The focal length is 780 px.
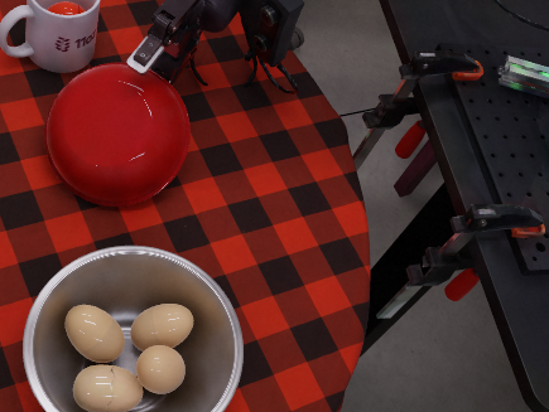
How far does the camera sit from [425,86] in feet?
3.00

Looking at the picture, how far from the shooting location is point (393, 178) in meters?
1.97

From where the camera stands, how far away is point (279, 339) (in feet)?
2.75

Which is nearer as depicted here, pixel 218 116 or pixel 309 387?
pixel 309 387

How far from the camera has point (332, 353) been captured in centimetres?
84.6

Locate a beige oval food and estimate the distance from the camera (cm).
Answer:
(125, 386), 72.1 cm

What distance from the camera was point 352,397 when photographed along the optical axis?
163.4cm

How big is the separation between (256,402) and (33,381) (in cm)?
23.2

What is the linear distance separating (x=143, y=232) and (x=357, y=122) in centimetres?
125.7

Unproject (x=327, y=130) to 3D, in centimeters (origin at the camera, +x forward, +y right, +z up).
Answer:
(100.9, 6.8, 9.8)

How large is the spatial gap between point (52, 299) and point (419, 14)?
570 millimetres

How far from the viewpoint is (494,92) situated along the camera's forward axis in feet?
3.03

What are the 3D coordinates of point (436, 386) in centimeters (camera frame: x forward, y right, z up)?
(170.2, 34.6, -38.7)

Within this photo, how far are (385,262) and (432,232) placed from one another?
139 mm

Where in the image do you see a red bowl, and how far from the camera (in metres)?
[106, 125], 0.811 metres

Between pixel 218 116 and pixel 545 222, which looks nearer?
pixel 545 222

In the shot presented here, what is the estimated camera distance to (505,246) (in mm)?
821

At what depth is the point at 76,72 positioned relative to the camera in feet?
3.10
